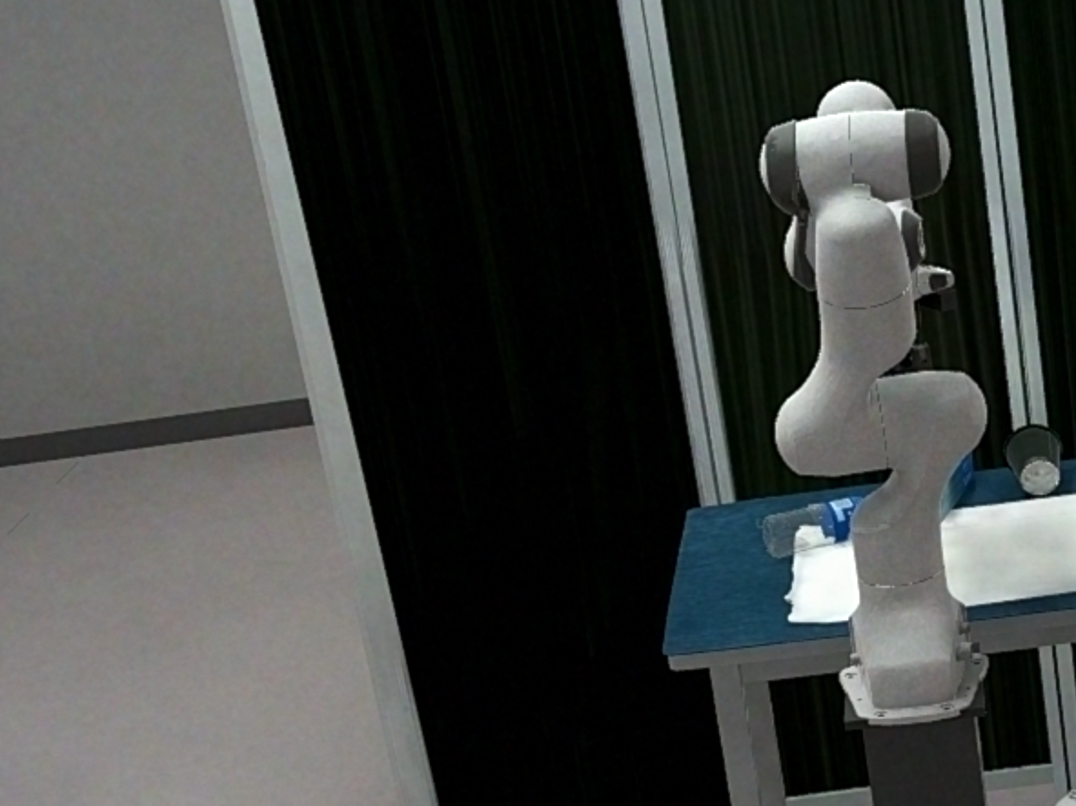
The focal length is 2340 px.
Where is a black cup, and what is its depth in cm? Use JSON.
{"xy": [1036, 459], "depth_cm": 350.3}
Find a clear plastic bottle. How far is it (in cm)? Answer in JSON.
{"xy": [807, 526], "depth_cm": 341.1}
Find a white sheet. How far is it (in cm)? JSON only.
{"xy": [1016, 570], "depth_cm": 323.4}
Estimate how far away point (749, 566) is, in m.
3.426
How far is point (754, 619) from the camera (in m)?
3.226
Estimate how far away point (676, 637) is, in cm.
320.6
